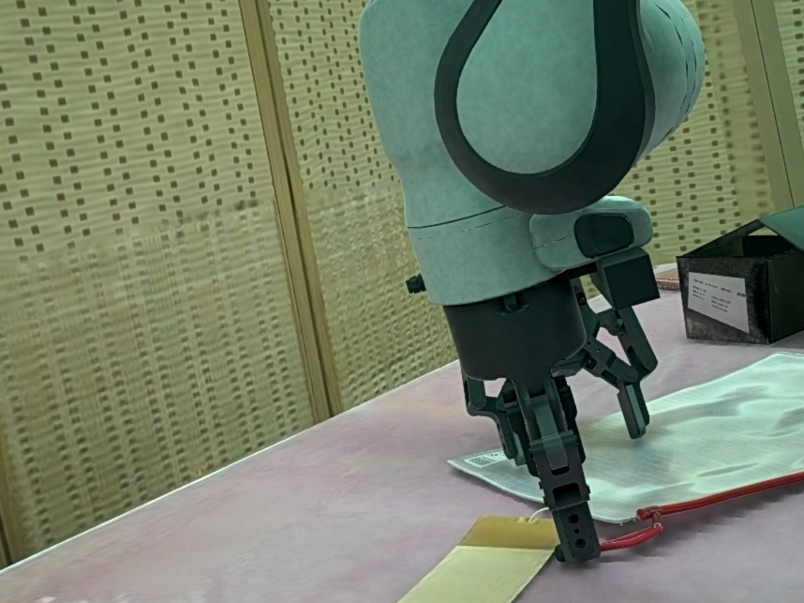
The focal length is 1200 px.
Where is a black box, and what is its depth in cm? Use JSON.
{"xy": [728, 302], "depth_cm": 117.5}
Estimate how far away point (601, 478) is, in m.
0.850
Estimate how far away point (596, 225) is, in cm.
65.3
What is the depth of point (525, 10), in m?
0.515
